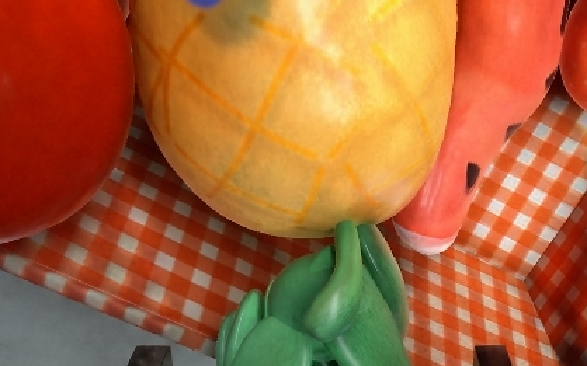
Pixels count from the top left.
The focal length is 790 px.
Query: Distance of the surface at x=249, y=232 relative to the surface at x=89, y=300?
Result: Around 5.7 cm
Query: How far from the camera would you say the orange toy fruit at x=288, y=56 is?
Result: Around 15.6 cm
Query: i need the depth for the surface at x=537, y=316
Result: Around 27.1 cm
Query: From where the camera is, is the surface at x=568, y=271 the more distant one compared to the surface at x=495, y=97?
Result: Yes
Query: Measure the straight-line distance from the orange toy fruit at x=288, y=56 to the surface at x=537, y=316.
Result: Around 16.1 cm
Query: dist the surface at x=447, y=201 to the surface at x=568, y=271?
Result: Around 6.6 cm
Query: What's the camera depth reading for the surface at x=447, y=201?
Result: Around 23.0 cm
